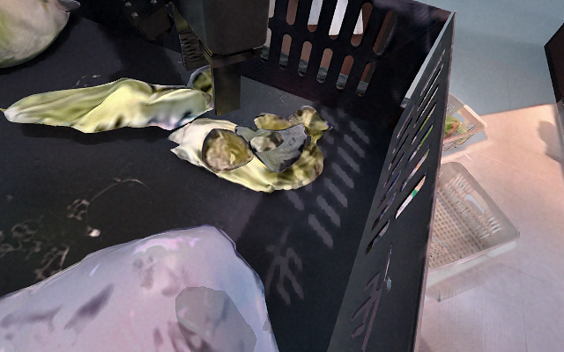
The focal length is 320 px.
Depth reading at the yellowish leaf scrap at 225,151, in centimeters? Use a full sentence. In camera coordinates, the yellowish leaf scrap at 225,151 has a depth of 31.3 centimetres.
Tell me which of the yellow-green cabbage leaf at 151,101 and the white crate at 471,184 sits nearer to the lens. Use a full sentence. Of the yellow-green cabbage leaf at 151,101 and the white crate at 471,184, the one in front from the camera's view is the yellow-green cabbage leaf.
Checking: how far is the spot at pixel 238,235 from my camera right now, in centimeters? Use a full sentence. From the lens, the spot at pixel 238,235 is about 29.1 centimetres away.
